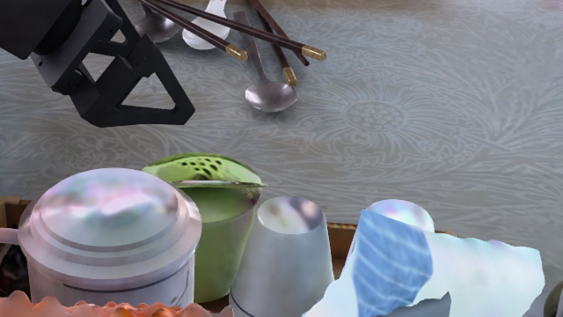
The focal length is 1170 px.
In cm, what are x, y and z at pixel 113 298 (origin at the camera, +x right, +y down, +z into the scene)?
(-8.4, 7.0, 58.5)

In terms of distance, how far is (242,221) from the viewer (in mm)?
689

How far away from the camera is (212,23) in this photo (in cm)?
103.6

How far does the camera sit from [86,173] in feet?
2.067

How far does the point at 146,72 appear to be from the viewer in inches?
30.13

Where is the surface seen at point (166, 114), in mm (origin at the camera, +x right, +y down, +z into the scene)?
(-79, -31, 808)

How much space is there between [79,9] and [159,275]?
0.258 m

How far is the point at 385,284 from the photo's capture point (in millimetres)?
593

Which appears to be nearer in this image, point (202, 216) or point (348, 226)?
point (202, 216)

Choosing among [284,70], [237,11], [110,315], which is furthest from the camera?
[237,11]

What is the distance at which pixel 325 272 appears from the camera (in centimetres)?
68.0

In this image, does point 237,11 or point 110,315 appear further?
point 237,11

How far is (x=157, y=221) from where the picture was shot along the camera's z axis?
59.5cm

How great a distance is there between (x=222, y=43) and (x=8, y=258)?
0.299 meters

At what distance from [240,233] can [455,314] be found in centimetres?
13.8

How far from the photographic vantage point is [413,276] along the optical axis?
59.7 cm
